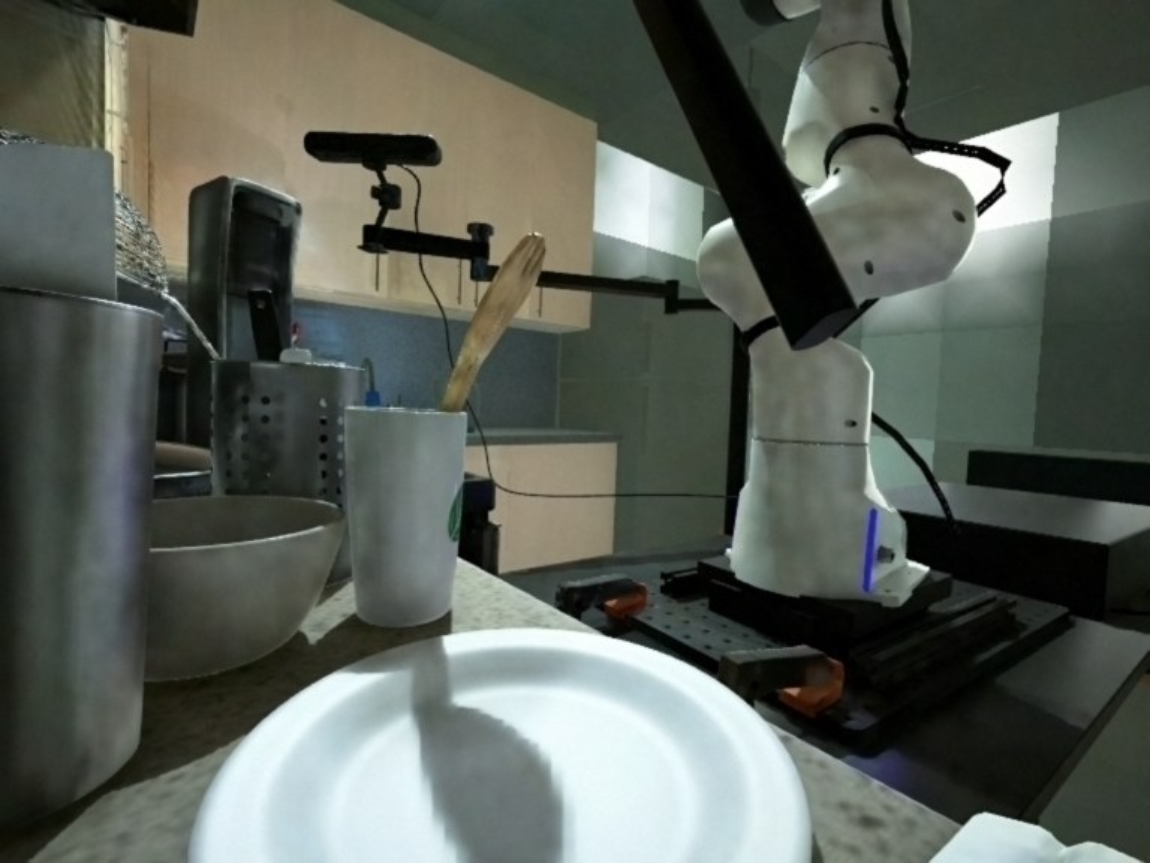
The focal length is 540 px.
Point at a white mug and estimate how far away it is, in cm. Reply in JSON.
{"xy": [400, 474], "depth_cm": 35.6}
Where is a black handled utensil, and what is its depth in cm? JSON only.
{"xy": [270, 322], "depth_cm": 43.4}
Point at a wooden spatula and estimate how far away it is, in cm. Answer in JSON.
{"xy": [508, 277], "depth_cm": 35.2}
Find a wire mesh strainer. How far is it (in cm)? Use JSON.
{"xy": [168, 298], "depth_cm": 41.7}
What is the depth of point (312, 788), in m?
0.207
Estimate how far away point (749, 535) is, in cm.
54.0
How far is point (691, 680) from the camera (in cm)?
27.6
